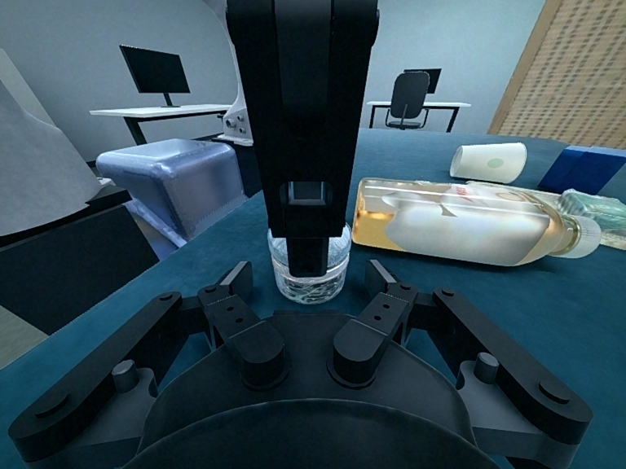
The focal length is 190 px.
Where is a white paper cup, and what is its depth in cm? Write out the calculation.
Pixel: (488, 160)
Edges: (488, 144), (488, 180)
Size in pixels = 180 − 144 = 36 px
Real size ≈ 5.8 cm
Distance = focal length × real size ÷ size in pixels = 190 × 5.8 ÷ 36 = 30.6 cm
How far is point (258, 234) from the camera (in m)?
0.22
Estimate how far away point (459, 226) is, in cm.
15.3
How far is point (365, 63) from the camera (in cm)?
3.6
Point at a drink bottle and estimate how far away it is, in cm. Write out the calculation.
Pixel: (416, 230)
Edges: (355, 206), (578, 237)
Size in pixels = √((578 − 355)² + (237 − 206)²) = 225 px
Real size ≈ 17.5 cm
Distance = focal length × real size ÷ size in pixels = 190 × 17.5 ÷ 225 = 14.8 cm
